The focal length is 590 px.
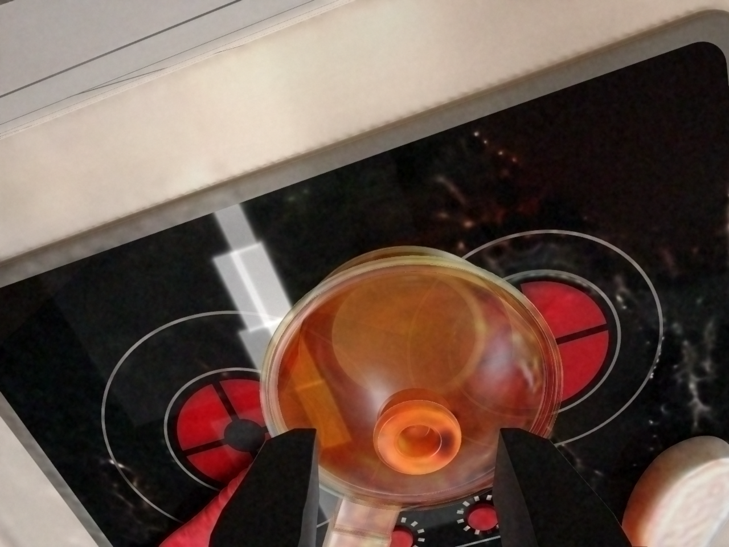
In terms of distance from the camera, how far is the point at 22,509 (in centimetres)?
24.7

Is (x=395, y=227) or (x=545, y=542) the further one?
(x=395, y=227)

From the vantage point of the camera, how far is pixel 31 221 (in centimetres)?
19.5

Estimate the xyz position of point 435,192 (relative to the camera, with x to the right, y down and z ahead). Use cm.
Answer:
(2.3, -2.6, 18.8)

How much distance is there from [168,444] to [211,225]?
0.093 metres

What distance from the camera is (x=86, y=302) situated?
203mm

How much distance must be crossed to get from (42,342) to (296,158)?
114 millimetres

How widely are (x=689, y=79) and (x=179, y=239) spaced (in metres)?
0.165

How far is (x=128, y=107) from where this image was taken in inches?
7.11

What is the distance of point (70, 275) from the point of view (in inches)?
7.83

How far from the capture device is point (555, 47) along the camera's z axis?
0.571ft

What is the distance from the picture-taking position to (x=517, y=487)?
0.125 metres

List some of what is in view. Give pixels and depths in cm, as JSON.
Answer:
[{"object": "clear orange lid", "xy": [369, 392], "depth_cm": 16.1}, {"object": "clear orange pot", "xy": [409, 254], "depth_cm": 17.2}]

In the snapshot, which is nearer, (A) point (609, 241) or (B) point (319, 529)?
(A) point (609, 241)

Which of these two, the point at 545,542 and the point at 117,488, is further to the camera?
the point at 117,488

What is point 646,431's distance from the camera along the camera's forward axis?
0.226 metres

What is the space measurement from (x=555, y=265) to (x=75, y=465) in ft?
0.648

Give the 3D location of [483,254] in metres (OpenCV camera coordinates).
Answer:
(0.040, -0.006, 0.196)
